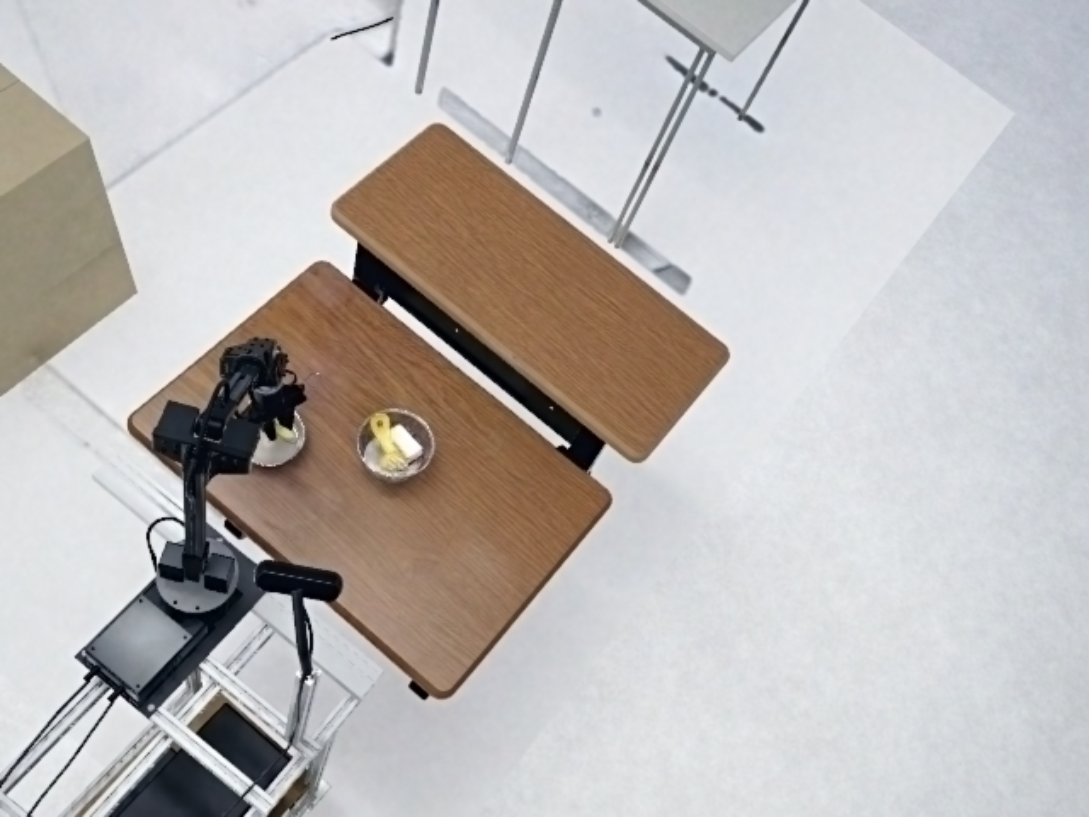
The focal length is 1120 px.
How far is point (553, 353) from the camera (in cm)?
166.1
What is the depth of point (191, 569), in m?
1.356
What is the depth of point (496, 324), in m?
1.660
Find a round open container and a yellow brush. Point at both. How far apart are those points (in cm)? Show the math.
Round open container: at (370, 443), depth ≈ 167.0 cm
Yellow brush: at (400, 462), depth ≈ 164.5 cm
Gap in the image plane ≈ 5.6 cm
Depth gap = 167.0 - 164.5 = 2.5 cm
Straight-line distance = √(gap in the image plane² + depth gap²) = √(5.6² + 2.5²) = 6.1 cm
